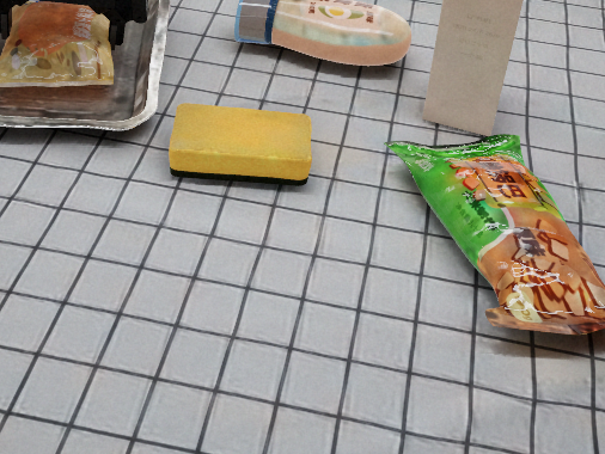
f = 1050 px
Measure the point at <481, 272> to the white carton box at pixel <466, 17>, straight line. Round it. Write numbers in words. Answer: Twenty-two centimetres.
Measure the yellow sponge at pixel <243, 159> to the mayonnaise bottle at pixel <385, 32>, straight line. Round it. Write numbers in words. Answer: Twenty-two centimetres.
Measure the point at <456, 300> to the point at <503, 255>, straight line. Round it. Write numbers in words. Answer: Five centimetres.
